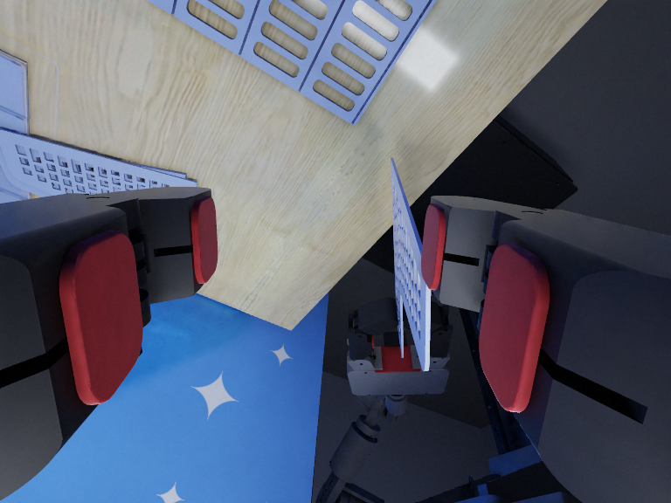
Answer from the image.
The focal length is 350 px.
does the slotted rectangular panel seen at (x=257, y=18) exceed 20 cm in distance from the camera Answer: yes
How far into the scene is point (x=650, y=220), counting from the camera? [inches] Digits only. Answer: 57
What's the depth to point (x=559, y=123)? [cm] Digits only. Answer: 120
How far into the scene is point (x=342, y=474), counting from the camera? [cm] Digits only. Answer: 80
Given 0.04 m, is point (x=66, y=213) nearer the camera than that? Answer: no
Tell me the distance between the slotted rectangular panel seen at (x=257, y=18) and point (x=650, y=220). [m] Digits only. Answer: 1.74
